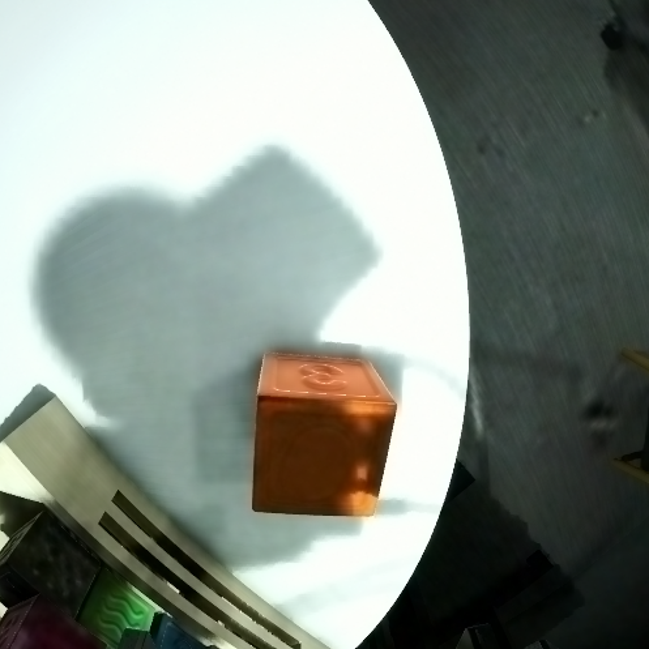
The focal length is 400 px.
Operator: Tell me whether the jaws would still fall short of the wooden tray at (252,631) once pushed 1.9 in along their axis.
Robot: Yes
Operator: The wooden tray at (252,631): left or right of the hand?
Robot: For the wooden tray at (252,631), it's left.
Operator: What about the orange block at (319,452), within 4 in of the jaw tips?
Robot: Yes
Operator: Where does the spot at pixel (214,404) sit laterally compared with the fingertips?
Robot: Should be 1.7 in left.
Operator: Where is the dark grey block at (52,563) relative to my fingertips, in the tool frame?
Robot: The TCP reaches the dark grey block at (52,563) after a tool-frame translation of 6.0 in left, 3.0 in down and 3.0 in forward.
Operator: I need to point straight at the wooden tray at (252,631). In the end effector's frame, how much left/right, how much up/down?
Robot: Move the gripper 1.2 in left and 5.0 in down.
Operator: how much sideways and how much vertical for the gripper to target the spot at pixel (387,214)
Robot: Shift it 1.6 in right and 4.5 in up.
